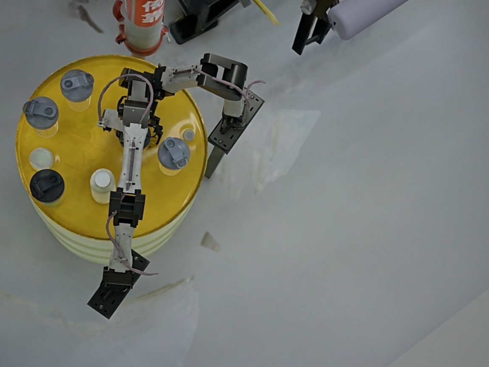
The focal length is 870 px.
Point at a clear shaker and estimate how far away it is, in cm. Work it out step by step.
Pixel: (35, 112)
Edge pixels: (34, 98), (49, 128)
Size in pixels = √((49 - 34)² + (128 - 98)²) = 34 px
Real size ≈ 9.4 cm
Depth = focal length · real size / size in pixels = 870 · 9.4 / 34 = 240.5 cm
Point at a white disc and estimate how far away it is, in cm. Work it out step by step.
Pixel: (42, 162)
Edge pixels: (29, 161), (53, 156)
Size in pixels = √((53 - 29)² + (161 - 156)²) = 25 px
Real size ≈ 7.2 cm
Depth = focal length · real size / size in pixels = 870 · 7.2 / 25 = 250.6 cm
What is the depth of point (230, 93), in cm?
230.4
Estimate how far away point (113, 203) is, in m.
2.229
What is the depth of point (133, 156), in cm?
221.7
